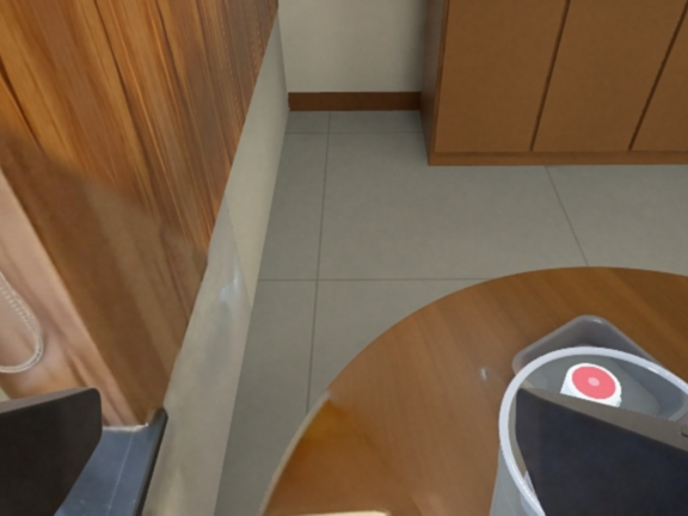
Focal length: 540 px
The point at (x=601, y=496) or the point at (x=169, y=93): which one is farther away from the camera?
The point at (x=169, y=93).
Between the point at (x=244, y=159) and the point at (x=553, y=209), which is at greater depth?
The point at (x=553, y=209).
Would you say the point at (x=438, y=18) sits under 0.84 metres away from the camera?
No.
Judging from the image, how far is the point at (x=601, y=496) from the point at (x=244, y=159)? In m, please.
1.40 metres.
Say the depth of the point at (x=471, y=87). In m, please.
1.72 metres.
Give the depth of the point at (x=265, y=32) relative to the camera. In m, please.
1.71 metres.
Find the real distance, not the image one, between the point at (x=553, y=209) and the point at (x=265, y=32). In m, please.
1.10 metres.
